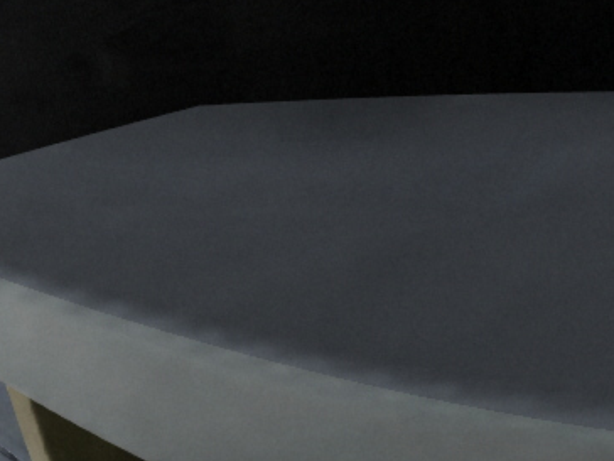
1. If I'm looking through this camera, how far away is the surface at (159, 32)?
1146 mm
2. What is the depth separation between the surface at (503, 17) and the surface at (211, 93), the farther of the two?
329 mm
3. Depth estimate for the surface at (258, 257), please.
66 mm
